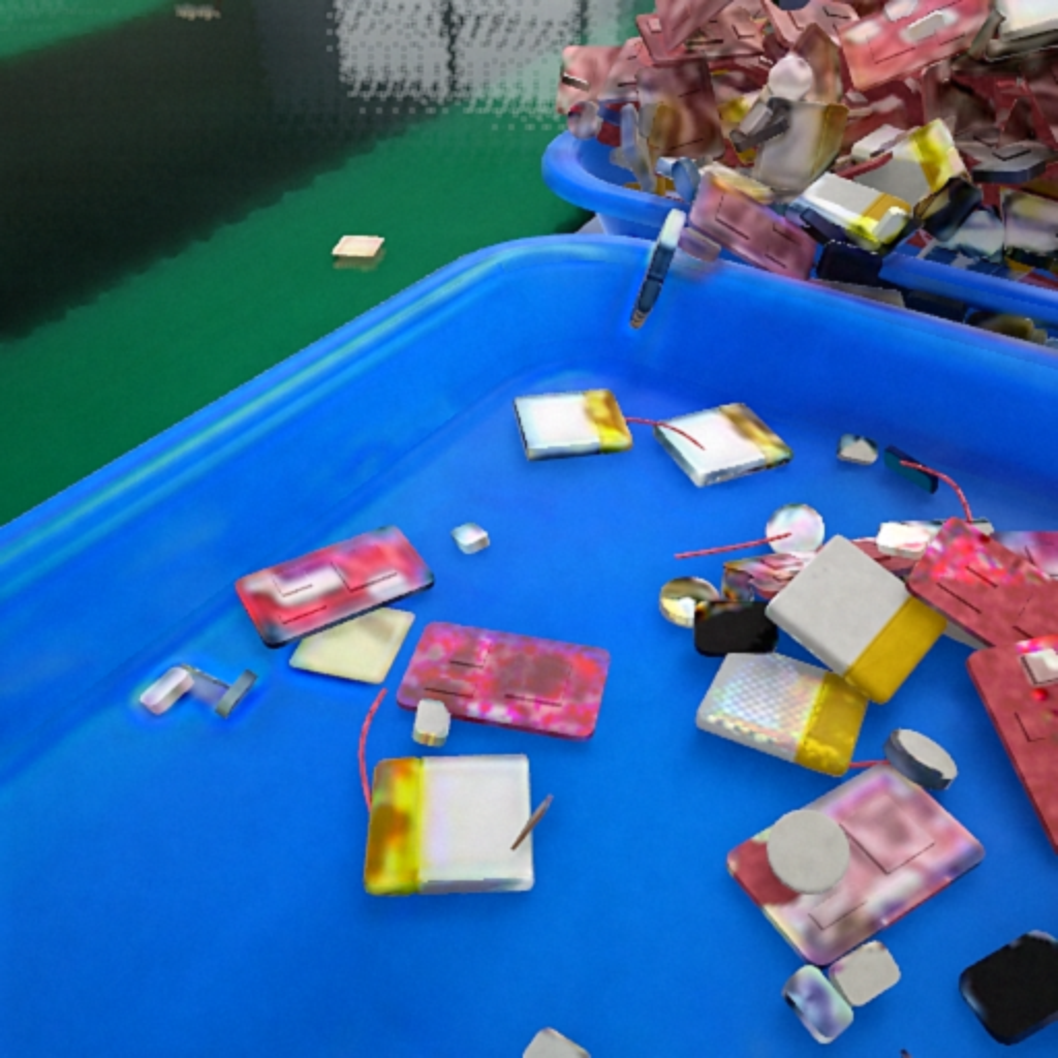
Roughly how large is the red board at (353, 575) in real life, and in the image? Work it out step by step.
Actual span ≈ 2.8 cm
Edges: (250, 617), (416, 551)
Apparent span = √((416 - 250)² + (617 - 551)²) = 179 px
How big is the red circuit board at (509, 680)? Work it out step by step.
Actual span ≈ 2.8 cm
Edges: (409, 662), (600, 697)
Apparent span = √((600 - 409)² + (697 - 662)²) = 194 px
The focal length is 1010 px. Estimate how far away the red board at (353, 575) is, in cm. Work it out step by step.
Depth = focal length · actual span / apparent span = 1010 · 2.8 / 179 = 15.8 cm
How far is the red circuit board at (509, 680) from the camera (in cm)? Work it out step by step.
Depth = focal length · actual span / apparent span = 1010 · 2.8 / 194 = 14.6 cm
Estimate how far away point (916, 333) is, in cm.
18.4
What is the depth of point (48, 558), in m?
0.14
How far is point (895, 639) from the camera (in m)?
0.14
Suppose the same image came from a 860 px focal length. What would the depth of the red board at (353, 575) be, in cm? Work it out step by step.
Depth = focal length · actual span / apparent span = 860 · 2.8 / 179 = 13.5 cm
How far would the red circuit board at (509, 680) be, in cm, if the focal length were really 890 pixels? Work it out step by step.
Depth = focal length · actual span / apparent span = 890 · 2.8 / 194 = 12.8 cm
